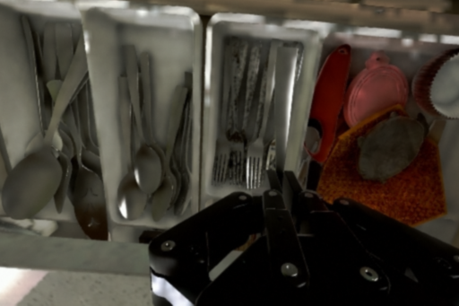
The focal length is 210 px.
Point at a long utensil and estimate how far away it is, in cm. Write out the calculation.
Position in the image: (31, 56)
Edge pixels: (25, 16), (44, 136)
Apparent span = √((44 - 25)² + (136 - 16)²) = 121 px
Real span ≈ 14.4 cm
Depth = focal length × real span / apparent span = 210 × 14.4 / 121 = 25.0 cm
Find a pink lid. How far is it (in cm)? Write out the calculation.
Position in the image: (369, 86)
Edge pixels: (345, 96), (404, 73)
Apparent span = √((404 - 345)² + (96 - 73)²) = 63 px
Real span ≈ 8.1 cm
Depth = focal length × real span / apparent span = 210 × 8.1 / 63 = 27.0 cm
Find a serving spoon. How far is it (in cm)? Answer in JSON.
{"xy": [44, 176], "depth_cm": 28.9}
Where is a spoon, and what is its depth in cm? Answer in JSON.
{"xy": [161, 192], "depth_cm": 31.9}
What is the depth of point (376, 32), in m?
0.224
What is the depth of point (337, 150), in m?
0.279
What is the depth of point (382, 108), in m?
0.280
